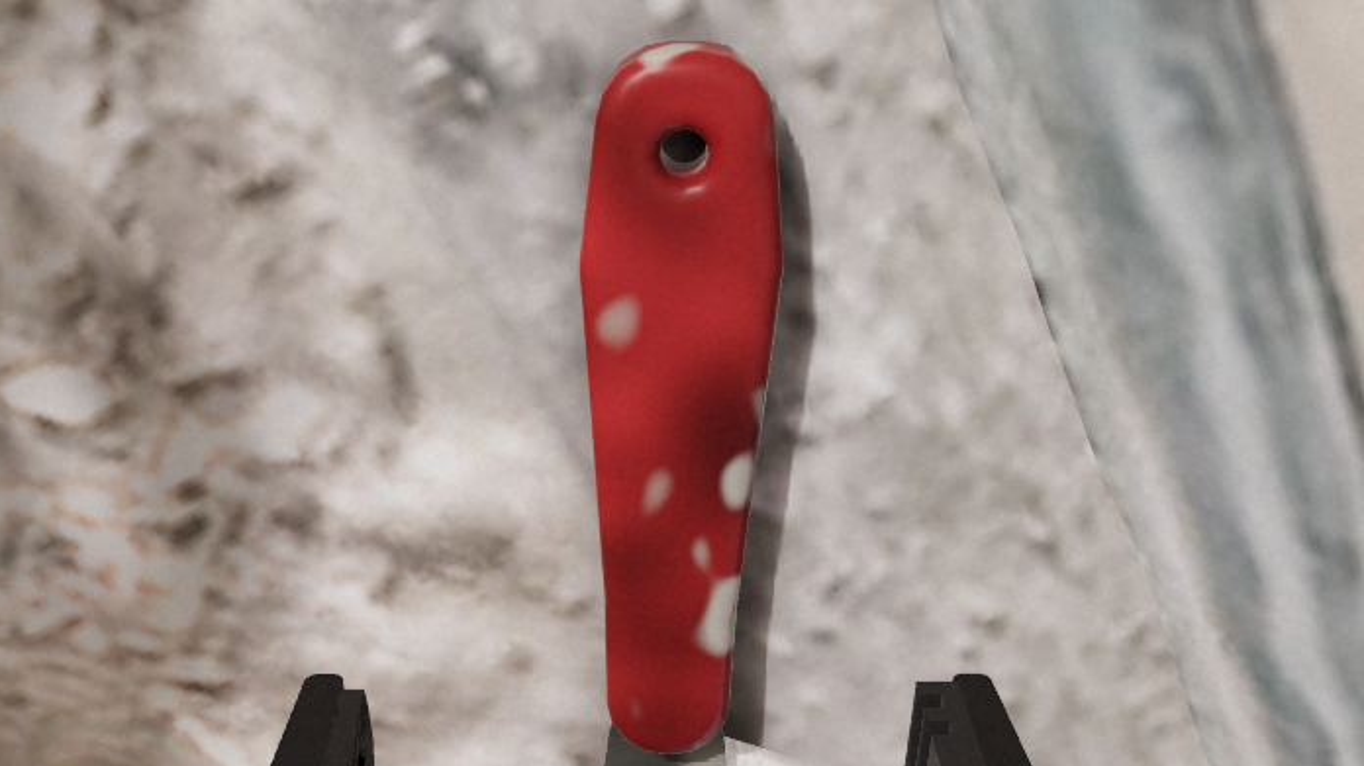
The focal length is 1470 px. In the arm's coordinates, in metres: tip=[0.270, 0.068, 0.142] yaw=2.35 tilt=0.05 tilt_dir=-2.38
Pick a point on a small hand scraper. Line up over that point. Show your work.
Small hand scraper: pixel (661, 245)
Spot straight below the gripper: (636, 471)
Error right in the picture ≈ 0.003 m
Error up in the picture ≈ 0.032 m
Picture right, in the arm's axes = (cos(yaw), sin(yaw)) = (cos(2.35), sin(2.35)) = (-0.703, 0.711)
Picture up, in the arm's axes = (-sin(yaw), cos(yaw)) = (-0.711, -0.703)
Move = error right * picture right + error up * picture up = 0.003 * (-0.703, 0.711) + 0.032 * (-0.711, -0.703) = (-0.025, -0.020) m
Goal = tip + move = (0.270, 0.068) + (-0.025, -0.020) = (0.245, 0.048) m
Distance to move = sqrt((-0.025)^2 + (-0.020)^2) = 0.032 m
Already lined up (within 0.02 m)? 0.032 >= 0.02, so no
